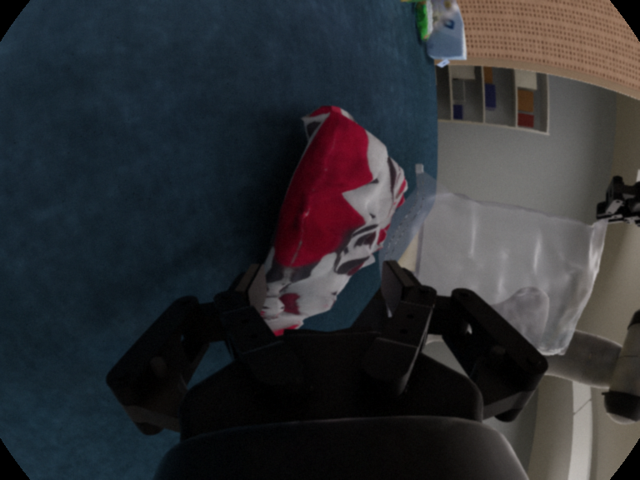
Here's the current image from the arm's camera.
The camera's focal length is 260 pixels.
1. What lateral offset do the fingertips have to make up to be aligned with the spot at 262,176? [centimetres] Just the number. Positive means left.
4.8
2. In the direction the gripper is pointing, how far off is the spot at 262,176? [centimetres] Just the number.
6.6
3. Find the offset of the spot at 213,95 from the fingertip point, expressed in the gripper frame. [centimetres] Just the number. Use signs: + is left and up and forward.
7.3, 11.6, 2.8
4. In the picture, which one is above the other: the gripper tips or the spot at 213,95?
the spot at 213,95
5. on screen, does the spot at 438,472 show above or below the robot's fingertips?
below
